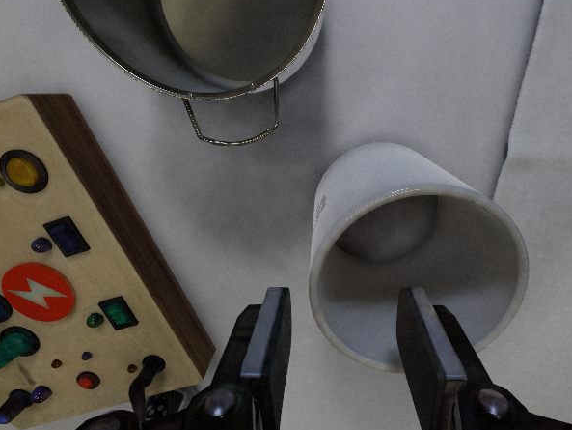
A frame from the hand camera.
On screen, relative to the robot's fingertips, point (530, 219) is higher.
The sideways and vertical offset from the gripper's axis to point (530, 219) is 126 mm right and 12 mm down.
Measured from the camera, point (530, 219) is 212 mm away.
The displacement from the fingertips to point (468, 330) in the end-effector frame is 55 mm right, 28 mm down and 23 mm forward.
